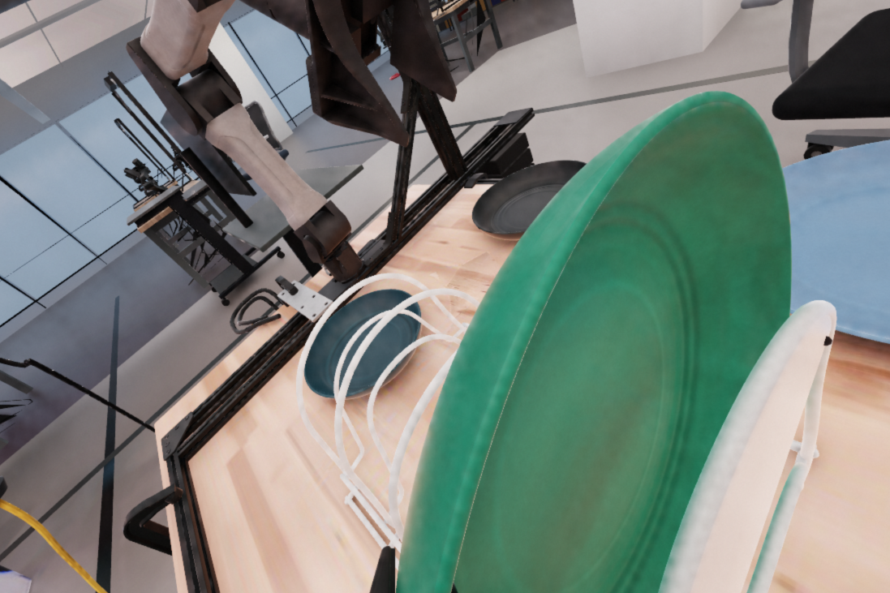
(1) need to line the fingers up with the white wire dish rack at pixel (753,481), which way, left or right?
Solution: Right
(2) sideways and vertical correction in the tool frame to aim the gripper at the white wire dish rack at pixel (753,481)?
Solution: Right 9.1 cm / up 1.3 cm
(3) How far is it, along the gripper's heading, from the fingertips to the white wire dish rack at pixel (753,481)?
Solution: Approx. 1.3 cm
